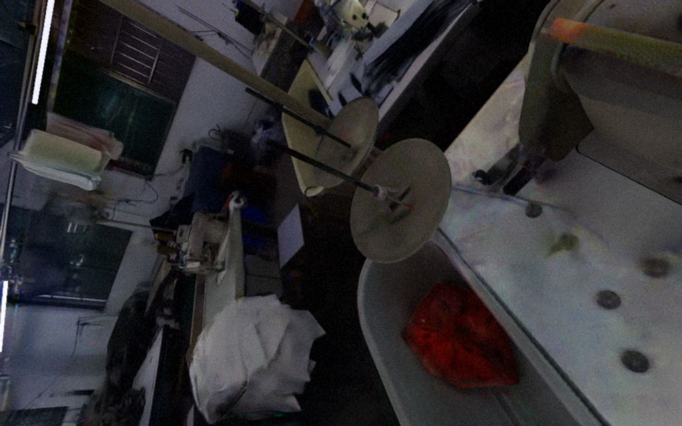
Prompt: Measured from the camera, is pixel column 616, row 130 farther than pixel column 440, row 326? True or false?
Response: false

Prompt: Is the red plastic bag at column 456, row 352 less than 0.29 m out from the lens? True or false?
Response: false

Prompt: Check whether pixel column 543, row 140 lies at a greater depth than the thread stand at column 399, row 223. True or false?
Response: true

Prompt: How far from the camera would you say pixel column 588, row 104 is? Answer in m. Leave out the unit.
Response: 0.374

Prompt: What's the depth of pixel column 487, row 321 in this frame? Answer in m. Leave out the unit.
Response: 0.690

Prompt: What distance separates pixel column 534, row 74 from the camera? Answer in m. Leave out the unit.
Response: 0.389

